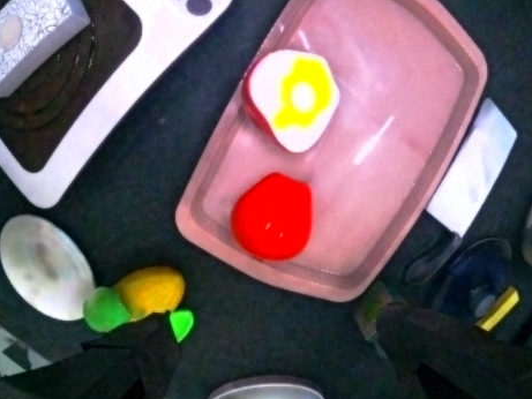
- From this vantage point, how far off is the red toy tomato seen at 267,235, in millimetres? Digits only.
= 160
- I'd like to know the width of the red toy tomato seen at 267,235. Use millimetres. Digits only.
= 50
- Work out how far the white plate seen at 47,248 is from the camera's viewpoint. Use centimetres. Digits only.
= 18.6
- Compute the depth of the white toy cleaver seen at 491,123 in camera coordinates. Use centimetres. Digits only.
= 18.3
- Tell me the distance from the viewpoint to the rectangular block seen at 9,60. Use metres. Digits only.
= 0.107
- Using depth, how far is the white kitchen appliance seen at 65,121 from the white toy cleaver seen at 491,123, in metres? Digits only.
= 0.295
